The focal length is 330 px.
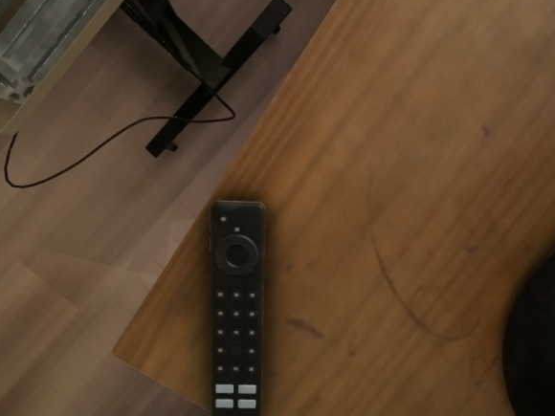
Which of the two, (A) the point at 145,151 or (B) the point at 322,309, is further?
(A) the point at 145,151

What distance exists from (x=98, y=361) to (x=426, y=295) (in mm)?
1333

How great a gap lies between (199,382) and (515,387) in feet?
0.70

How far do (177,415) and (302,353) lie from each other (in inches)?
50.31

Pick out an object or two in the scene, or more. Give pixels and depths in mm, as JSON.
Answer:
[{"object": "black remote", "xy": [233, 304], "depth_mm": 196}]

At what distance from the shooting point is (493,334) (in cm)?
22.2

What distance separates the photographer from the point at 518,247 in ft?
0.71

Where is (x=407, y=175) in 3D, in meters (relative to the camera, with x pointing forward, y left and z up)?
(0.209, -0.081, 0.020)

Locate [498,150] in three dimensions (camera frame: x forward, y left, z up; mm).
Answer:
(210, -138, 36)

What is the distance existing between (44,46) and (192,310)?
1.149 ft

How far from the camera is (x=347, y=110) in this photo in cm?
20.3

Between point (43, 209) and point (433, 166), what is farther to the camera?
point (43, 209)

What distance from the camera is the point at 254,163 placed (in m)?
0.20

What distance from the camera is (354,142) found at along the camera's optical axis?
205 millimetres

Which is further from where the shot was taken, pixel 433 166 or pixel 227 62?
pixel 227 62

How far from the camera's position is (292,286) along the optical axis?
21.3 cm

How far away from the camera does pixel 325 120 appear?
203 millimetres

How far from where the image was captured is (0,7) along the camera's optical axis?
0.37 m
